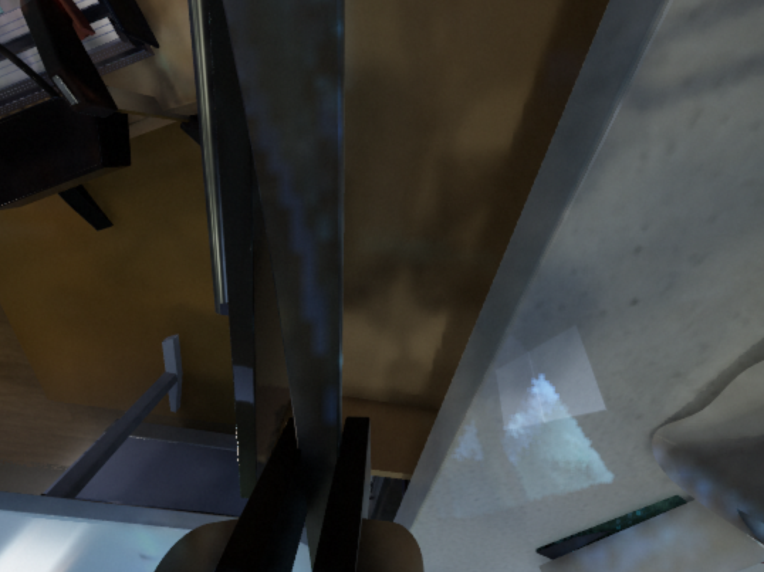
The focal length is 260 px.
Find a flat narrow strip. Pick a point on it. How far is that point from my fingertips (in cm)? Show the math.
Where the fingertips would meet: pixel (330, 444), depth ≈ 8.1 cm
Flat narrow strip: pixel (634, 517), depth ≈ 23.4 cm
Ahead = object depth - fingertip depth = 23.4 - 8.1 = 15.3 cm
Right of the fingertips ≈ 23.6 cm
Down from the fingertips ≈ 16.4 cm
Straight-line distance = √(ahead² + right² + down²) = √(15.3² + 23.6² + 16.4²) = 32.6 cm
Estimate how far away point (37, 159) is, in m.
0.242
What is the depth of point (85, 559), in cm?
65.3
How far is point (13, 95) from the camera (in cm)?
23.1
